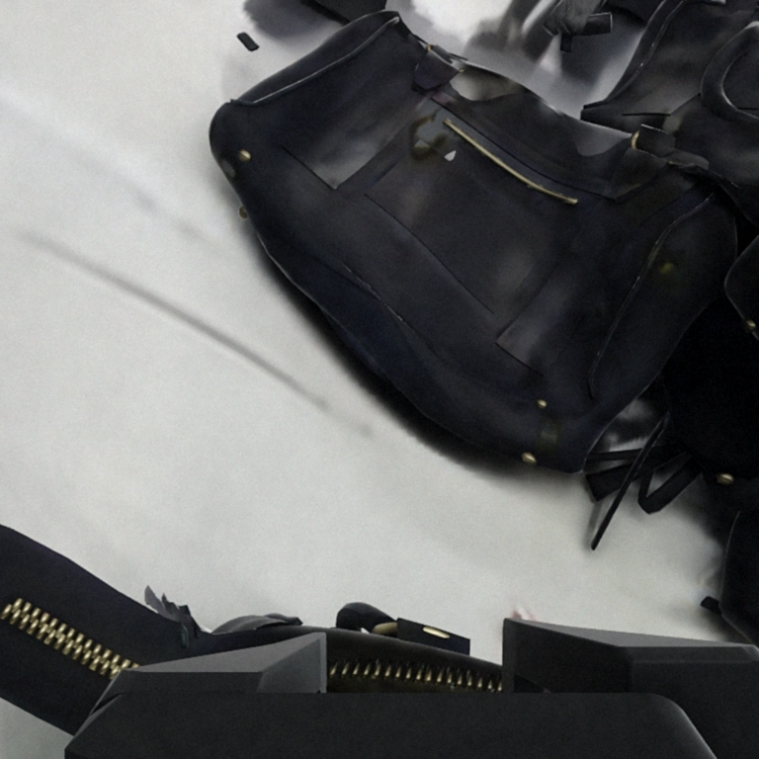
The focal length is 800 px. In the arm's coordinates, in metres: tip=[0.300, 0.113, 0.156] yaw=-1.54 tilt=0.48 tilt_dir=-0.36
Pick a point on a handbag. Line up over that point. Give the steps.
Handbag: at (426, 157)
Going straight down, the gripper lands at: (348, 649)
Offset right in the picture: about 0.080 m
Offset up in the picture: about 0.310 m
Picture right, in the arm's axes = (cos(yaw), sin(yaw)) = (cos(-1.54), sin(-1.54)) = (0.031, -1.000)
Picture up, in the arm's axes = (-sin(yaw), cos(yaw)) = (1.000, 0.031)
Move = offset right * picture right + offset up * picture up = 0.080 * (0.031, -1.000) + 0.310 * (1.000, 0.031) = (0.312, -0.070) m
Target = tip + move = (0.300, 0.113) + (0.312, -0.070) = (0.612, 0.043) m
Distance to move = sqrt(0.312^2 + (-0.070)^2) = 0.320 m
Lined up before the move (within 0.02 m)? 0.320 >= 0.02, so no
